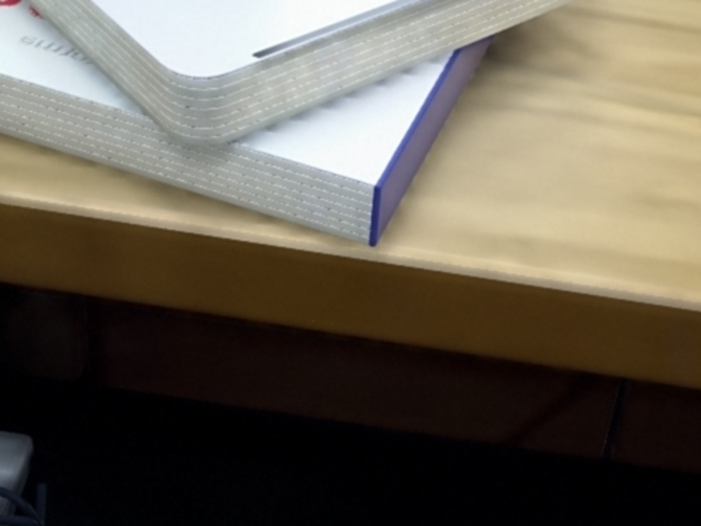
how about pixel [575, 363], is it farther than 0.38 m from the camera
No.
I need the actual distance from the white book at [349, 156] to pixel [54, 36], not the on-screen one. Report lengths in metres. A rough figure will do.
I'd say 0.06 m.
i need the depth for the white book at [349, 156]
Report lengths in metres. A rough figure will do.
That's 0.25 m.
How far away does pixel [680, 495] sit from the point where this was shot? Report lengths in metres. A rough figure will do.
1.41 m, roughly.
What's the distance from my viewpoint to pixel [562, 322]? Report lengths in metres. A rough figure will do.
0.26 m, roughly.
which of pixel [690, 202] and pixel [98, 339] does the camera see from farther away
Looks like pixel [98, 339].
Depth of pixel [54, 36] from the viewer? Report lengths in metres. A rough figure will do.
About 0.27 m from the camera.
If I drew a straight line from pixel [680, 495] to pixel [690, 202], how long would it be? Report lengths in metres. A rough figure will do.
Approximately 1.18 m.
